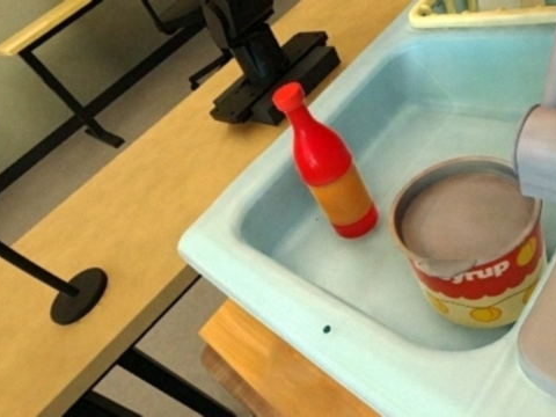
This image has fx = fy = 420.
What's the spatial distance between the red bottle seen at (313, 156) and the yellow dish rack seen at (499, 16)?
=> 158 millimetres
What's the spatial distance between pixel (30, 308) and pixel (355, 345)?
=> 502 millimetres
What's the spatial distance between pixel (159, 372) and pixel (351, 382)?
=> 804 millimetres
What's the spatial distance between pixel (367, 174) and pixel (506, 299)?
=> 156 millimetres
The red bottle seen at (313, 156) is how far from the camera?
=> 237 millimetres
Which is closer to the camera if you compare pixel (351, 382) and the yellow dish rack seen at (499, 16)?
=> pixel (351, 382)
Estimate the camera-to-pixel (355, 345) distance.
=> 167 millimetres
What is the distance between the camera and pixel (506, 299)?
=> 181 millimetres
